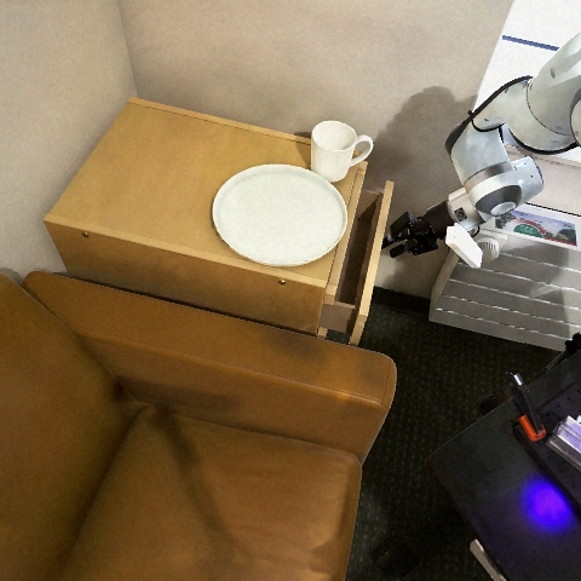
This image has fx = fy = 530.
(1) Would you mind estimating how wide the white plate near (245,205) is?
Solution: about 10.4 in
(2) Where along the depth axis is the white plate near (245,205), counting from the camera?
Solution: about 41.7 in
(3) How far away does the white mug sit from the point where this was shot?
Solution: about 44.0 in
